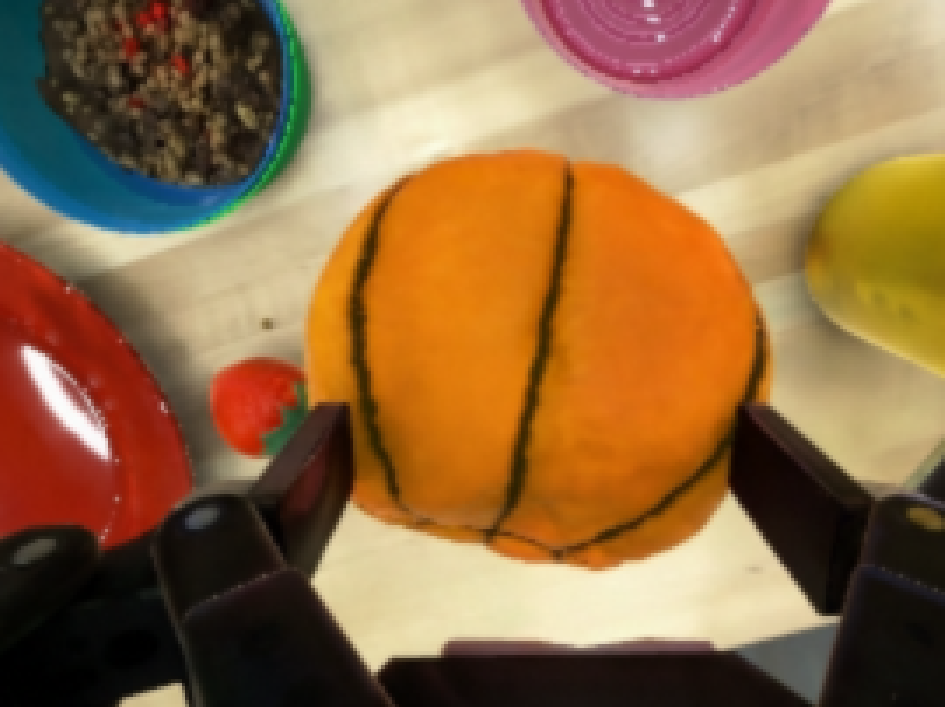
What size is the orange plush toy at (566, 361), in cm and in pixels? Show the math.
Physical size ≈ 10.4 cm
Edge pixels: (304, 294), (738, 406)
Apparent size = sqrt((738 - 304)^2 + (406 - 294)^2) = 448 px
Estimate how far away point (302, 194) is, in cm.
24.1
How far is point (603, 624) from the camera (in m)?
0.291
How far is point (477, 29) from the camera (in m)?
0.224
